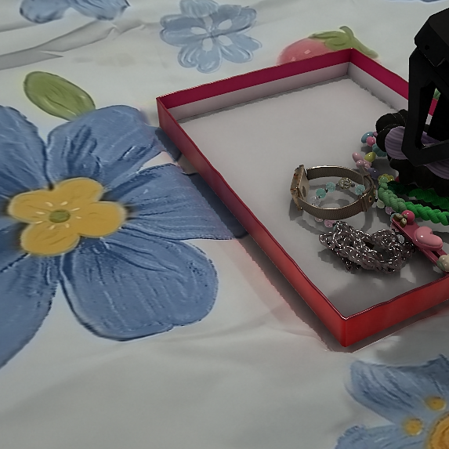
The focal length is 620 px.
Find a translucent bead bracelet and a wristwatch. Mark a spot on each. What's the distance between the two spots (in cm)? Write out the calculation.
Translucent bead bracelet: at (358, 190), depth ~ 46.6 cm
Wristwatch: at (302, 181), depth ~ 46.9 cm
Gap in the image plane ~ 4.3 cm
Depth gap = 46.9 - 46.6 = 0.3 cm
Straight-line distance = sqrt(gap in the image plane**2 + depth gap**2) = sqrt(4.3**2 + 0.3**2) = 4.3 cm
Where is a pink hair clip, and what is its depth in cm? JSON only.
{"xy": [431, 246], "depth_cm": 41.9}
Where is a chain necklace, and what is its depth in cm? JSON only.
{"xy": [358, 257], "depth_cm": 41.6}
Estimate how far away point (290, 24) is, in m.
0.689
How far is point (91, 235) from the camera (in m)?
0.444
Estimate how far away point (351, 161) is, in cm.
51.9
